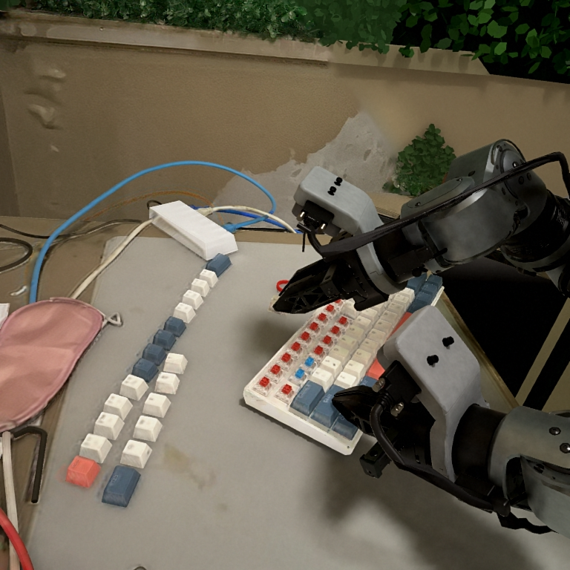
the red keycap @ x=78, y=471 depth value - 37.3 cm
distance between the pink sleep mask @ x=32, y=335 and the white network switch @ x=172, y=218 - 25.4 cm
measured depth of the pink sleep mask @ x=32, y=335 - 48.0 cm
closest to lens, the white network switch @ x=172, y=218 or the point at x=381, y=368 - the point at x=381, y=368
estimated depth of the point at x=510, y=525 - 30.8 cm
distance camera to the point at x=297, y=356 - 49.0 cm
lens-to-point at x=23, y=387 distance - 42.8 cm
